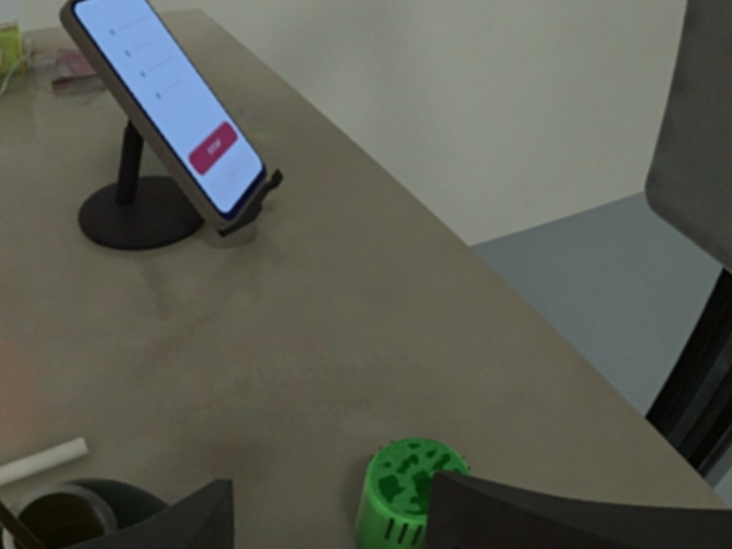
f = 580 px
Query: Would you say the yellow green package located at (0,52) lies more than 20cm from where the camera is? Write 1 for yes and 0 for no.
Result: 1
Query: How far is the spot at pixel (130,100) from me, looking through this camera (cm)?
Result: About 29.1cm from the camera.
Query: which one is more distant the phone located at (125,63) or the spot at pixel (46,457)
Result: That's the phone located at (125,63).
